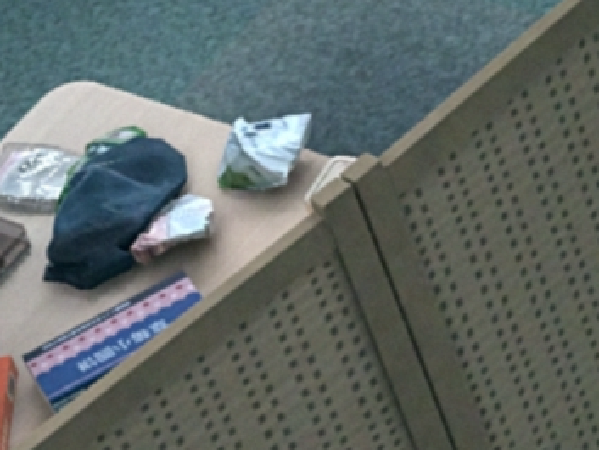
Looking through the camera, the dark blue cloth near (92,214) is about 4.64 m away.
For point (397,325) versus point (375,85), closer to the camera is point (397,325).
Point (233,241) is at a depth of 4.64 m.
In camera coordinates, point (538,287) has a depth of 3.28 m.
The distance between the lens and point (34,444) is 2.98 m.
